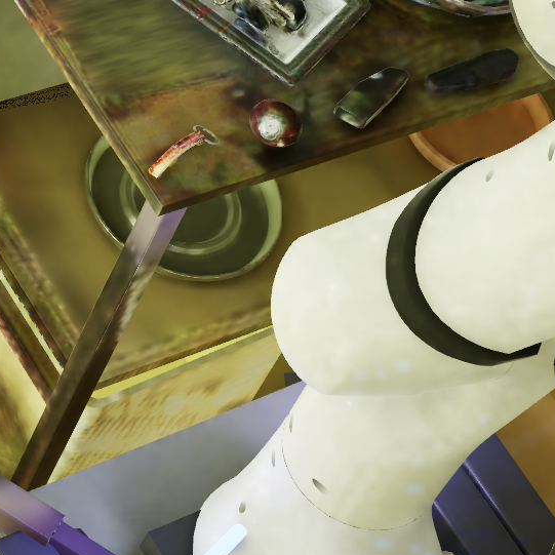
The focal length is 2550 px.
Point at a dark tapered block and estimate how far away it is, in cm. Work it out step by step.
Location: (363, 104)
Opposite edges: (360, 82), (384, 106)
Apparent span = sqrt((384 - 360)^2 + (106 - 82)^2) = 34 px
Physical span ≈ 3.1 cm
Depth = focal length * physical span / apparent span = 2550 * 3.1 / 34 = 232.5 cm
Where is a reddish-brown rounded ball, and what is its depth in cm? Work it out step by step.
Location: (266, 121)
Opposite edges: (250, 114), (301, 131)
Apparent span = sqrt((301 - 250)^2 + (131 - 114)^2) = 54 px
Physical span ≈ 4.6 cm
Depth = focal length * physical span / apparent span = 2550 * 4.6 / 54 = 217.2 cm
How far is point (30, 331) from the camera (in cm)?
241.6
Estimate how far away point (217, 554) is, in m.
1.693
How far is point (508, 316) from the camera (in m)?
1.406
